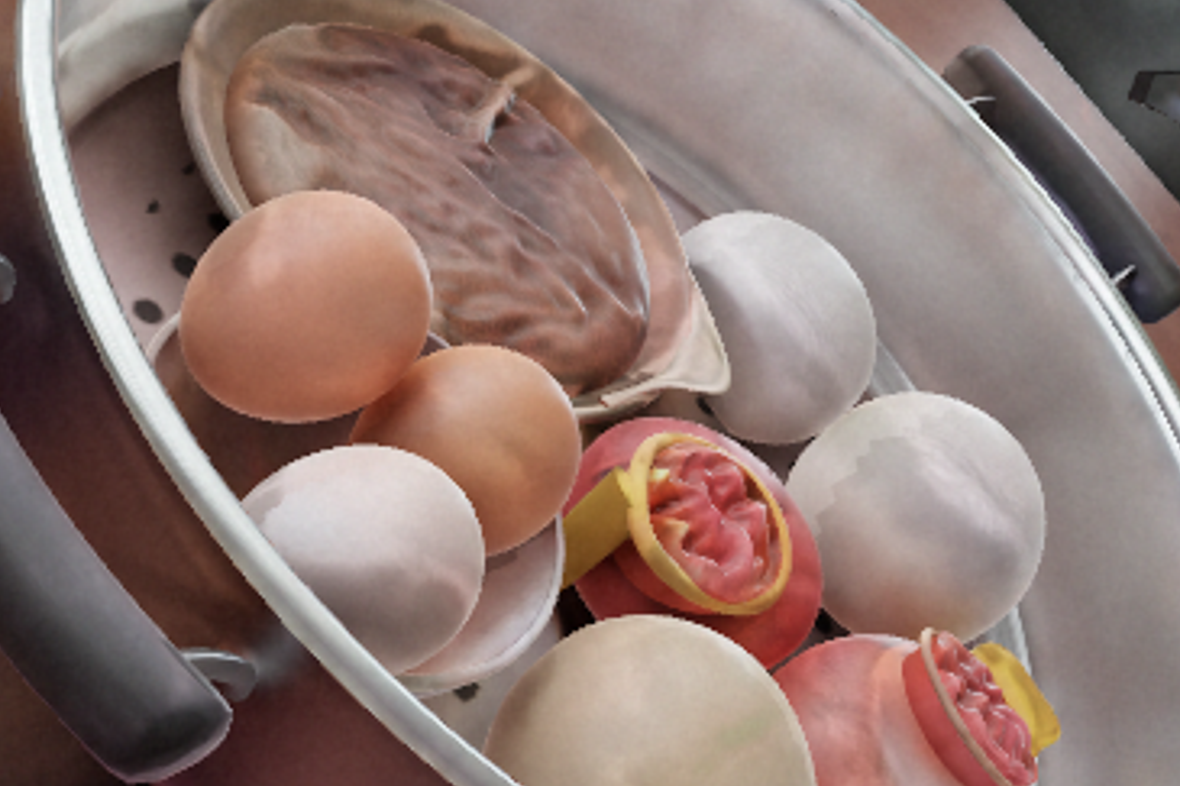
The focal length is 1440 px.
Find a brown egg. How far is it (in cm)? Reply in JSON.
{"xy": [344, 273], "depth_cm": 28.6}
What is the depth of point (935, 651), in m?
0.36
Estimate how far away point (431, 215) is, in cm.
38.7
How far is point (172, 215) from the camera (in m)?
0.38
